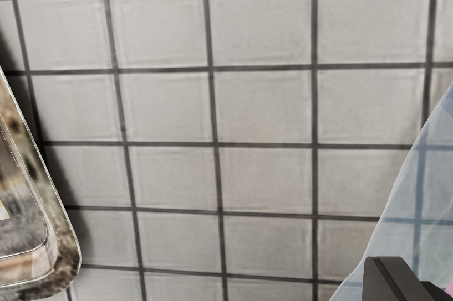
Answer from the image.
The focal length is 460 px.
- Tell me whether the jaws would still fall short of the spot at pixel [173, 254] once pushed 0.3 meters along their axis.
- Nope.
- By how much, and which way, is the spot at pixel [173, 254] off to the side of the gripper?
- Left 0.013 meters.
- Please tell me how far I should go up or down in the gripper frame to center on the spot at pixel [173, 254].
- Down 0.068 meters.
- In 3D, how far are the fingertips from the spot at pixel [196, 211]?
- Approximately 0.129 meters.
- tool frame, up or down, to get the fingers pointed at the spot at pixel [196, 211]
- Down.
